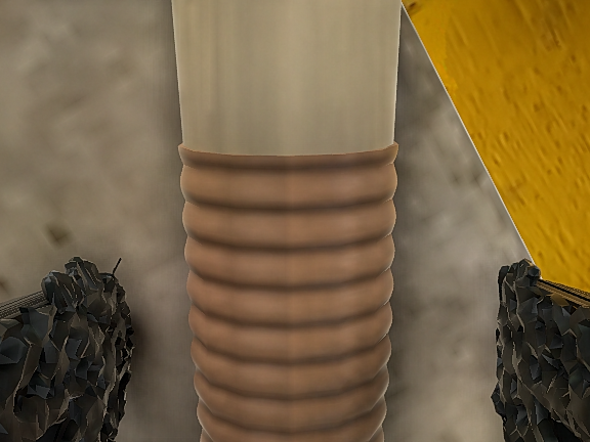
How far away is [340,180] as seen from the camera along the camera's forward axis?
6.7cm

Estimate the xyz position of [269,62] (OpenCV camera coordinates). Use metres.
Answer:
(-0.002, -0.015, 0.064)

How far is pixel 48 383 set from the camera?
6.5 centimetres

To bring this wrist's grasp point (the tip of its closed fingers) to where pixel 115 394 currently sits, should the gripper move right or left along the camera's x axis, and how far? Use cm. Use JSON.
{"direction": "left", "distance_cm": 2.6}

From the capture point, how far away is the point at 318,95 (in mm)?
65

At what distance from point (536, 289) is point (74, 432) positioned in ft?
0.181

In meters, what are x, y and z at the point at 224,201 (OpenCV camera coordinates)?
(-0.007, -0.002, 0.069)

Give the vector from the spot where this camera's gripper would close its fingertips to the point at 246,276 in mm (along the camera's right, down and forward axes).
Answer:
(-7, -7, -21)

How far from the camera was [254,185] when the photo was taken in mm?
67

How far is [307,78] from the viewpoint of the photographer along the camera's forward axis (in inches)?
2.53

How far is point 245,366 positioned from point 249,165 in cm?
2.3

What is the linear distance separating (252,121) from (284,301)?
19mm

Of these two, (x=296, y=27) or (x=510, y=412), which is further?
(x=510, y=412)

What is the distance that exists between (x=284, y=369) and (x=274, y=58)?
3.3 cm

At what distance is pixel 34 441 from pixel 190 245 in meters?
0.026

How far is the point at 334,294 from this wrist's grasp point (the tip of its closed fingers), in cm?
2.1

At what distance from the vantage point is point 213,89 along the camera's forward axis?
0.218ft

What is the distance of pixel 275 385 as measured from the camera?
0.072m

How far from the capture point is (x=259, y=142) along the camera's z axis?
0.217ft

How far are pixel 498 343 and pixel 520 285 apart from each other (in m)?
0.013

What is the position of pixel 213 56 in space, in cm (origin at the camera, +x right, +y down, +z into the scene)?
(-0.8, -1.7, 6.6)

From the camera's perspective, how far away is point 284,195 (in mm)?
66
